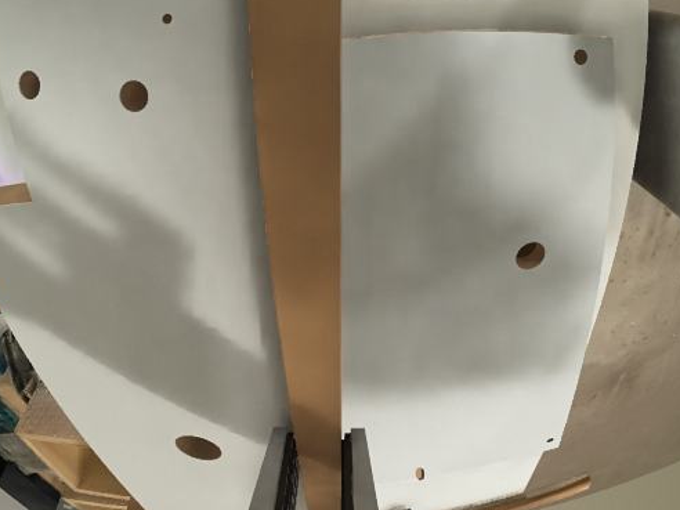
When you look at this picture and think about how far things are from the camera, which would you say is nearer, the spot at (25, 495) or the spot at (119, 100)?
The spot at (119, 100)
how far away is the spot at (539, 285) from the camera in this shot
~23.5 cm
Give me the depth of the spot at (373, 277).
~22.9 cm
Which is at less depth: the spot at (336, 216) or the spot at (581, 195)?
The spot at (336, 216)
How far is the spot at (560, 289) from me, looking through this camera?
~23.7 cm
